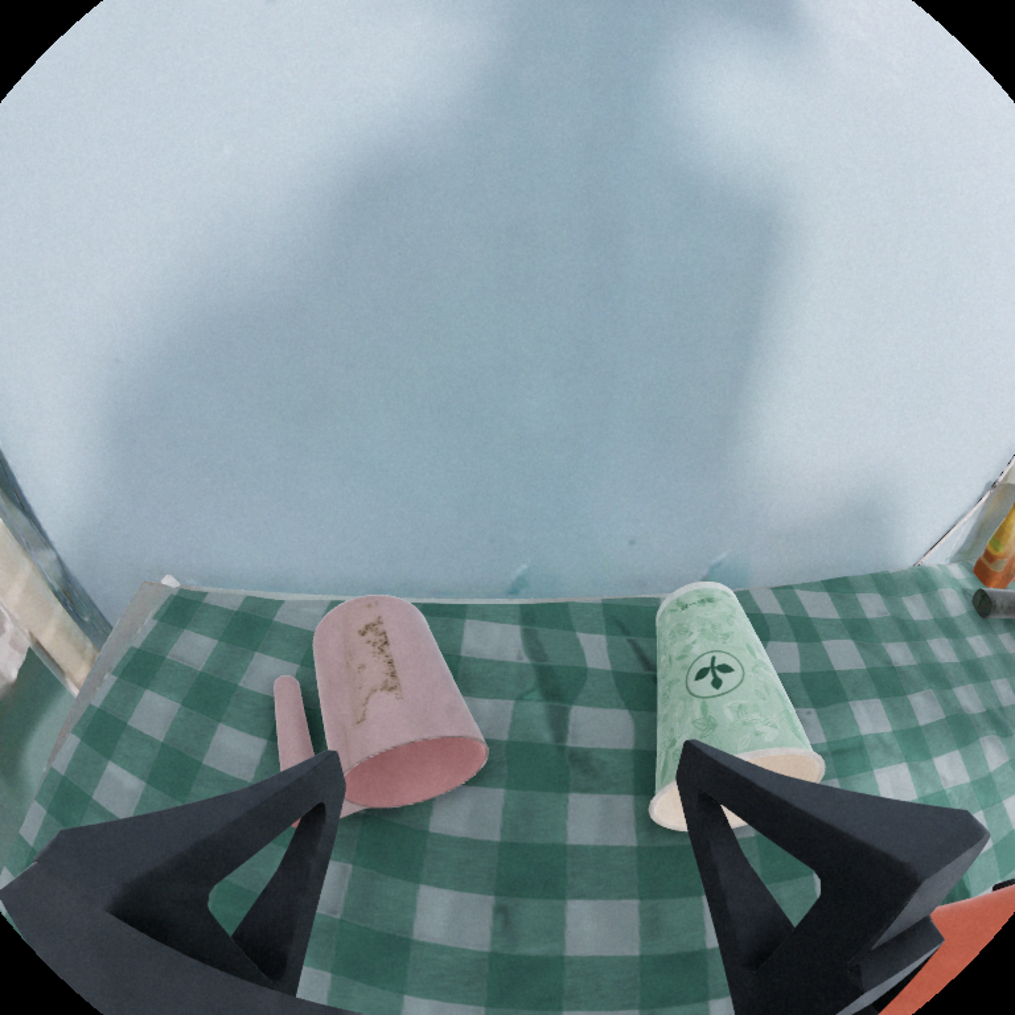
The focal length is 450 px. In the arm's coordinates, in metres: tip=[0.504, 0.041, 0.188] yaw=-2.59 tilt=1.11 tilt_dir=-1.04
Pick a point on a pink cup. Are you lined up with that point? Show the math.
Pink cup: pixel (419, 724)
Spot straight below the gripper: (498, 858)
Gap right in the image ≈ -0.035 m
Gap up in the image ≈ 0.043 m
Image right, in the arm's axes = (cos(yaw), sin(yaw)) = (cos(-2.59), sin(-2.59)) = (-0.852, -0.524)
Image up, in the arm's axes = (-sin(yaw), cos(yaw)) = (0.524, -0.852)
Move = gap right × image right + gap up × image up = -0.035 × (-0.852, -0.524) + 0.043 × (0.524, -0.852) = (0.052, -0.018) m
New position = tip + move = (0.504, 0.041) + (0.052, -0.018) = (0.556, 0.023) m
Distance to move = √(0.052² + (-0.018)²) = 0.055 m
Lined up (within 0.02 m)? 0.055 ≥ 0.02, so no
